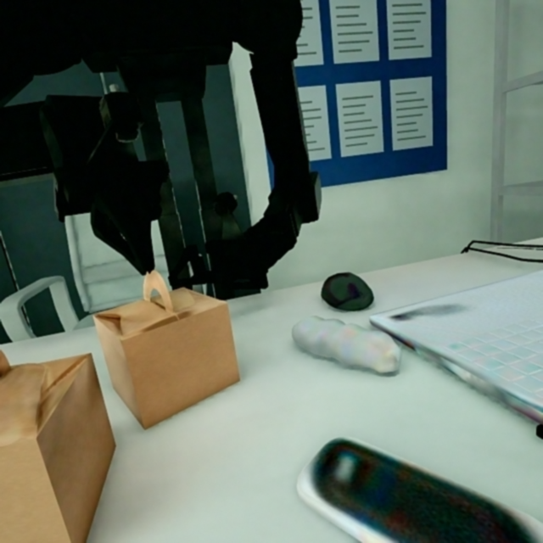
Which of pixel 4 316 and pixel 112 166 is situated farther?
pixel 4 316

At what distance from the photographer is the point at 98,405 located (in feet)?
0.864

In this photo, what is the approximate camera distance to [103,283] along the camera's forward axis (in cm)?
158.1

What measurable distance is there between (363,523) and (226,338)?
0.617 feet

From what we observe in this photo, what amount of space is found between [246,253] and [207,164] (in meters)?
0.367

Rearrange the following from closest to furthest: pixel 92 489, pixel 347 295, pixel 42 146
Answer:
pixel 92 489 → pixel 42 146 → pixel 347 295

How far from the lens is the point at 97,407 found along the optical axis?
260mm

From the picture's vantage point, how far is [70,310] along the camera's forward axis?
1.507 metres

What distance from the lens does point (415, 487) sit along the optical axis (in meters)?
0.201

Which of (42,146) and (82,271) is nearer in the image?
(42,146)

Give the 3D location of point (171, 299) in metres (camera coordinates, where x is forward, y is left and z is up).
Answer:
(0.350, 0.096, -0.027)

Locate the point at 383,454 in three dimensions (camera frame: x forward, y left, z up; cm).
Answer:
(22.6, -7.0, -11.4)

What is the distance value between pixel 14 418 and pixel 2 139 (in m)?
0.344

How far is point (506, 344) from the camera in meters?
0.331

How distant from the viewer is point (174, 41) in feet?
2.009

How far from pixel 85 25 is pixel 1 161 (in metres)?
0.324

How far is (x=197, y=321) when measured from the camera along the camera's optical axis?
318 mm
